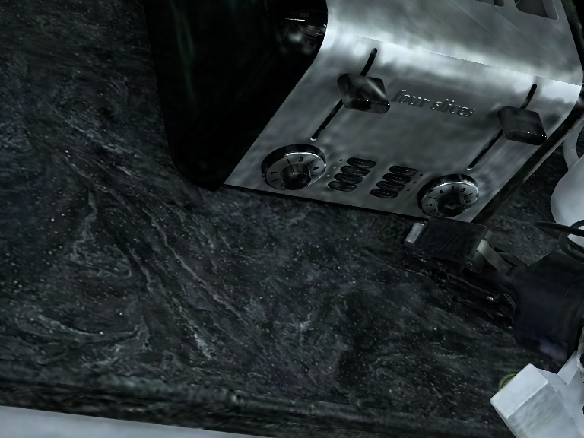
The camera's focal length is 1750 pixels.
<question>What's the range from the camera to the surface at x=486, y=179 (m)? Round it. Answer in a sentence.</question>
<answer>The depth of the surface at x=486, y=179 is 1.4m.</answer>
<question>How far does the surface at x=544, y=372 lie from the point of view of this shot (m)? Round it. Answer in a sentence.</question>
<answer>The distance between the lens and the surface at x=544, y=372 is 1.2m.</answer>
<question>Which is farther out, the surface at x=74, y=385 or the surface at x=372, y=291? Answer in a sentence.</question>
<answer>Of the surface at x=74, y=385 and the surface at x=372, y=291, the one with the larger depth is the surface at x=372, y=291.</answer>
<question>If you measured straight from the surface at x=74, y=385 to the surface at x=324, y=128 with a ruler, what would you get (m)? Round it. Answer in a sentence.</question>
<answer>The actual distance between the surface at x=74, y=385 and the surface at x=324, y=128 is close to 0.3m.</answer>
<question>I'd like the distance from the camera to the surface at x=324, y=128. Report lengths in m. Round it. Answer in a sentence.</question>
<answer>Judging by eye, the surface at x=324, y=128 is 1.3m from the camera.</answer>
